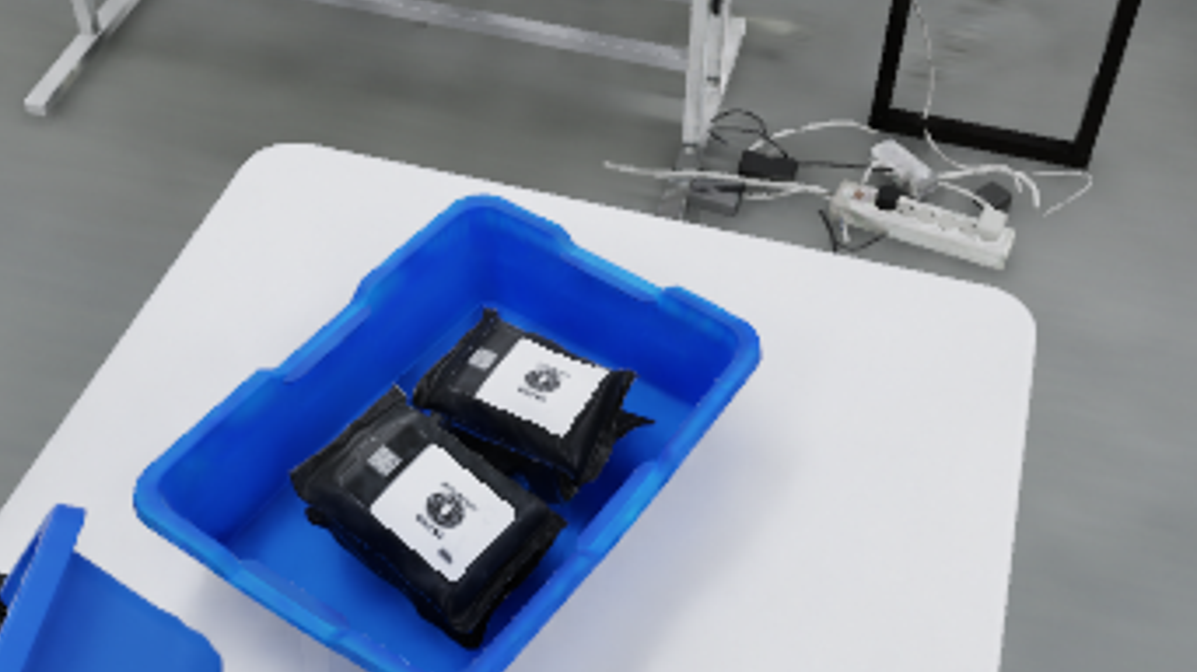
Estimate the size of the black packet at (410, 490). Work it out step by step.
Physical size ≈ 12.6 cm
Opposite edges: (343, 432), (510, 575)
Size in the image = √((510 - 343)² + (575 - 432)²) = 220 px
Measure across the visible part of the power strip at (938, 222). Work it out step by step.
Physical size ≈ 26.0 cm
Opposite edges: (836, 191), (1011, 244)
Size in the image = √((1011 - 836)² + (244 - 191)²) = 183 px
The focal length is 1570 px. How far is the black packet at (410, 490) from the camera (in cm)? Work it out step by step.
Distance = focal length · physical size / size in the image = 1570 · 12.6 / 220 = 89.9 cm
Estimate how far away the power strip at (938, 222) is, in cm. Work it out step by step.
Distance = focal length · physical size / size in the image = 1570 · 26.0 / 183 = 223.1 cm
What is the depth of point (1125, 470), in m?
2.002
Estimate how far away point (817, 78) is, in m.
2.498
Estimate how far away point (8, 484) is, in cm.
187.1
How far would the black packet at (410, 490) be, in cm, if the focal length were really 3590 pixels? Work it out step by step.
Distance = focal length · physical size / size in the image = 3590 · 12.6 / 220 = 205.6 cm
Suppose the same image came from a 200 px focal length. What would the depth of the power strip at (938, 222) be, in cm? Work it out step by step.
Distance = focal length · physical size / size in the image = 200 · 26.0 / 183 = 28.4 cm
